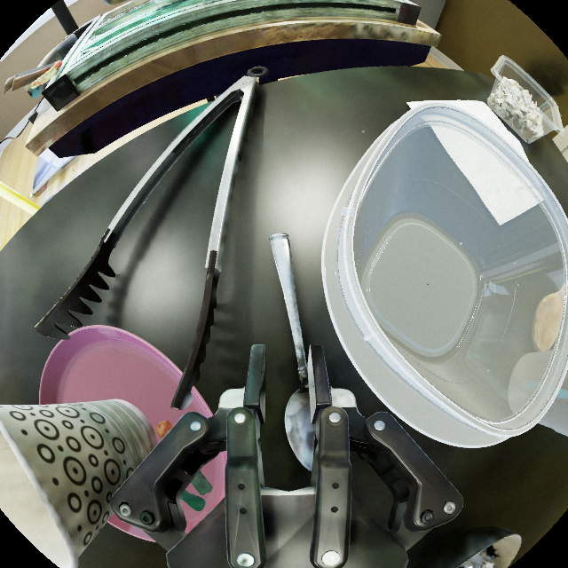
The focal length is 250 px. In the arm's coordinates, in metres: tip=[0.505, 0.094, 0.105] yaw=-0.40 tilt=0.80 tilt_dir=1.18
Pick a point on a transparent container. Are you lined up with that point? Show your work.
Transparent container: at (504, 309)
Spot straight below the gripper: (286, 353)
Offset right in the image ≈ 0.160 m
Offset up in the image ≈ 0.021 m
Image right, in the arm's axes = (cos(yaw), sin(yaw)) = (cos(-0.40), sin(-0.40)) = (0.921, -0.389)
Image up, in the arm's axes = (-sin(yaw), cos(yaw)) = (0.389, 0.921)
Move = offset right × image right + offset up × image up = 0.160 × (0.921, -0.389) + 0.021 × (0.389, 0.921) = (0.156, -0.043) m
New position = tip + move = (0.505, 0.094) + (0.156, -0.043) = (0.661, 0.051) m
Length of the move = √(0.156² + (-0.043)²) = 0.162 m
Lined up (within 0.02 m)? 0.162 ≥ 0.02, so no
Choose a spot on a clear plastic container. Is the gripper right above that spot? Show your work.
Clear plastic container: at (511, 120)
Spot straight below the gripper: (286, 353)
Offset right in the image ≈ 0.334 m
Offset up in the image ≈ 0.287 m
Image right, in the arm's axes = (cos(yaw), sin(yaw)) = (cos(-0.40), sin(-0.40)) = (0.921, -0.389)
Image up, in the arm's axes = (-sin(yaw), cos(yaw)) = (0.389, 0.921)
Move = offset right × image right + offset up × image up = 0.334 × (0.921, -0.389) + 0.287 × (0.389, 0.921) = (0.419, 0.134) m
New position = tip + move = (0.505, 0.094) + (0.419, 0.134) = (0.924, 0.228) m
Length of the move = √(0.419² + 0.134²) = 0.440 m
Lined up (within 0.02 m)? 0.440 ≥ 0.02, so no
